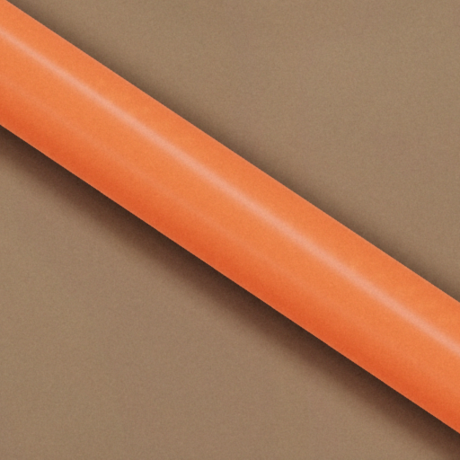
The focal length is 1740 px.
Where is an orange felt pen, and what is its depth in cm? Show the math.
Location: (114, 119)
Opposite edges: (113, 200), (172, 111)
Span in the image = √((172 − 113)² + (200 − 111)²) = 107 px
Real span ≈ 1.4 cm
Distance = focal length × real span ÷ span in the image = 1740 × 1.4 ÷ 107 = 22.8 cm
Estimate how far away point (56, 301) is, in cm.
23.0
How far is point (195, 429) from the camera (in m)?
0.225
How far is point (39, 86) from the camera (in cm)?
22.7
